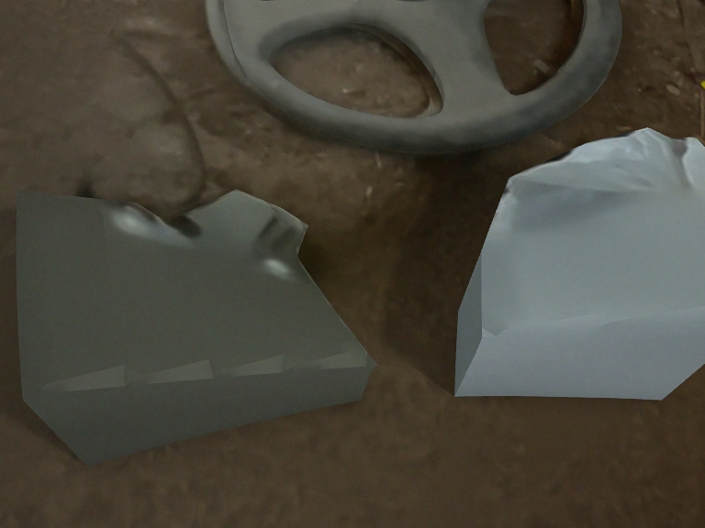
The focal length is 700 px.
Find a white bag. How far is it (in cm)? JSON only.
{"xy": [625, 282], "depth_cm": 47.3}
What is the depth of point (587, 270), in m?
0.485
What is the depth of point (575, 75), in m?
0.723
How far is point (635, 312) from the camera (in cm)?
45.8
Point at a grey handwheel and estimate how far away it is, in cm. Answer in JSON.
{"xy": [494, 119], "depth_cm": 68.8}
